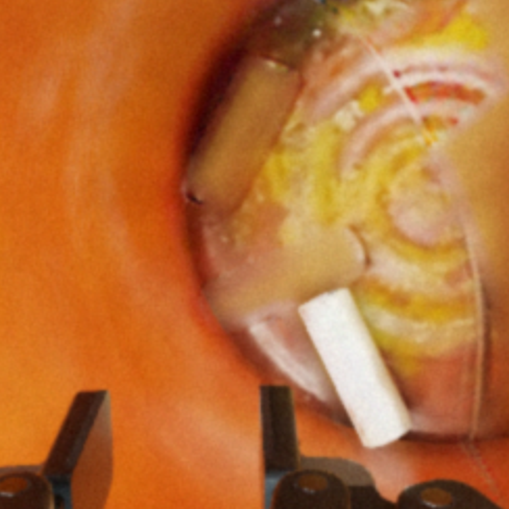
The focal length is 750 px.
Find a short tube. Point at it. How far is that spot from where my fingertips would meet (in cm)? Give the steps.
Where the fingertips would meet: at (185, 428), depth ≈ 16.5 cm
Short tube: at (361, 359), depth ≈ 29.1 cm
Ahead = object depth - fingertip depth = 29.1 - 16.5 = 12.6 cm
Right of the fingertips ≈ 5.6 cm
Down from the fingertips ≈ 0.6 cm
Total distance = sqrt(ahead^2 + right^2 + down^2) = sqrt(12.6^2 + 5.6^2 + 0.6^2) = 13.8 cm
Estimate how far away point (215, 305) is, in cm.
32.7
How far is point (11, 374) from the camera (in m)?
0.214
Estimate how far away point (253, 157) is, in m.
0.314
